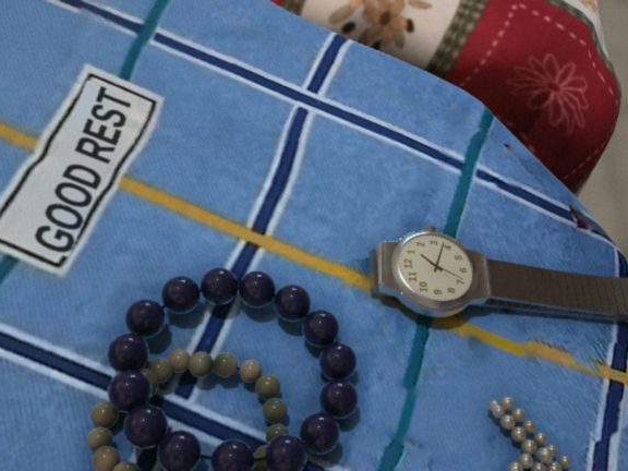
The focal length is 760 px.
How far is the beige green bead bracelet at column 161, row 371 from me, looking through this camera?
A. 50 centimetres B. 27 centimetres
B
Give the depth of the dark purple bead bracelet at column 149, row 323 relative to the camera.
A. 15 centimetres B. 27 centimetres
B
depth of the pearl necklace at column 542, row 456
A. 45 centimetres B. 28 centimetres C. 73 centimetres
B
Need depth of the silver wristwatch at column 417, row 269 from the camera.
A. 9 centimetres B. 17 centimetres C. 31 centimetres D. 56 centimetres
C
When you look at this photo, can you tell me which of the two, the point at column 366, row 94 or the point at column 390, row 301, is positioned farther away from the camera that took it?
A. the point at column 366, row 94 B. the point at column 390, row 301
A
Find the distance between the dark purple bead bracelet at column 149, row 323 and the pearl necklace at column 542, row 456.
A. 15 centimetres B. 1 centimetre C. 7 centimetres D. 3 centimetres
A
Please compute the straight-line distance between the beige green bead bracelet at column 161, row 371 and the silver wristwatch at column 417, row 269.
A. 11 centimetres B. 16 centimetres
A
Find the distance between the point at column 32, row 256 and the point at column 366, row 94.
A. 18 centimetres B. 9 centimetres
A
